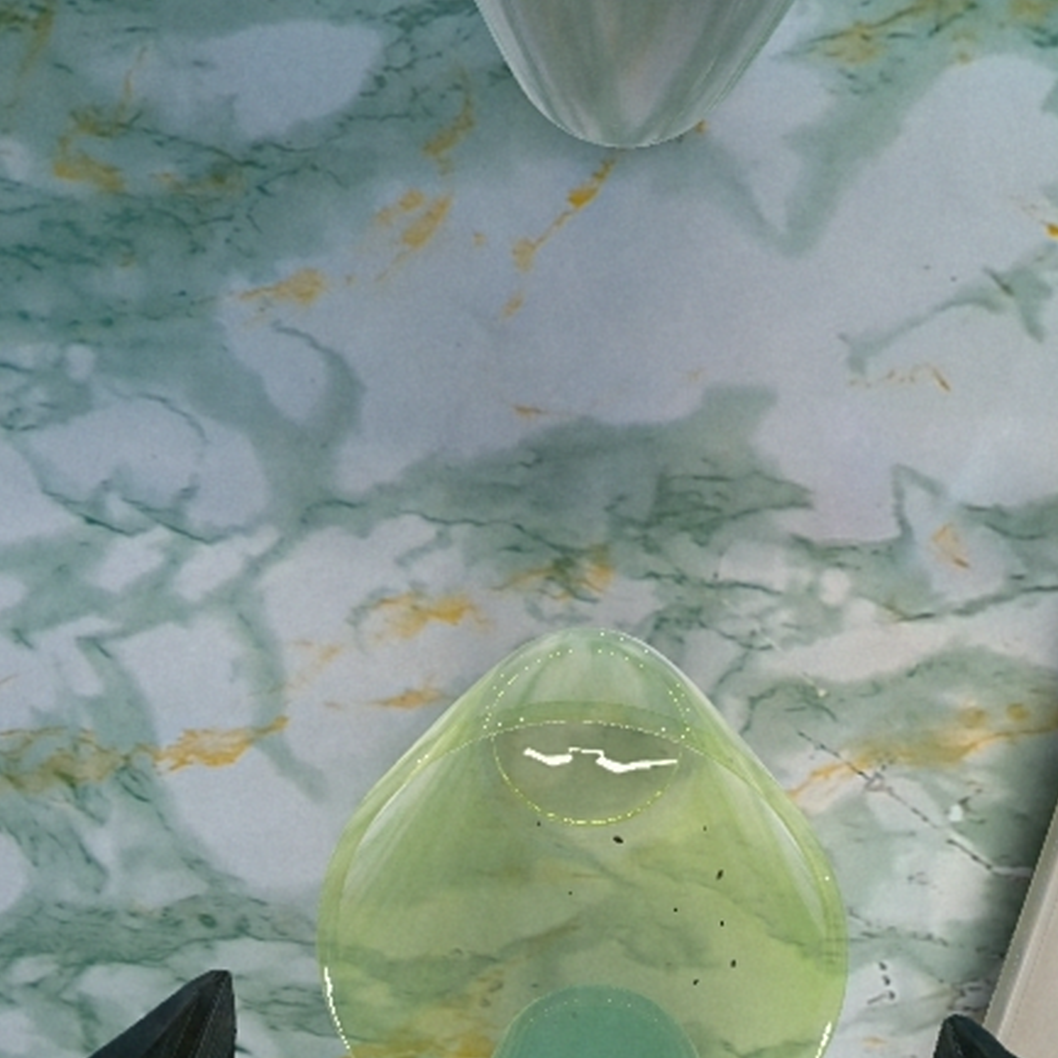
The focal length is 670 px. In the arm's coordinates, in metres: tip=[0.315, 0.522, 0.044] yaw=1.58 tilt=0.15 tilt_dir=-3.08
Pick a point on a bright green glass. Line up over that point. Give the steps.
Bright green glass: pixel (646, 893)
Where the gripper would land: (589, 770)
Error right in the image ≈ 0.014 m
Error up in the image ≈ -0.020 m
Image right, in the arm's axes = (cos(yaw), sin(yaw)) = (cos(1.58), sin(1.58)) = (-0.009, 1.000)
Image up, in the arm's axes = (-sin(yaw), cos(yaw)) = (-1.000, -0.009)
Move = error right · image right + error up · image up = 0.014 · (-0.009, 1.000) + (-0.020) · (-1.000, -0.009) = (0.020, 0.014) m
New position = tip + move = (0.315, 0.522) + (0.020, 0.014) = (0.335, 0.536) m
Length of the move = √(0.020² + 0.014²) = 0.024 m
Lined up before the move (within 0.02 m)? 0.024 ≥ 0.02, so no
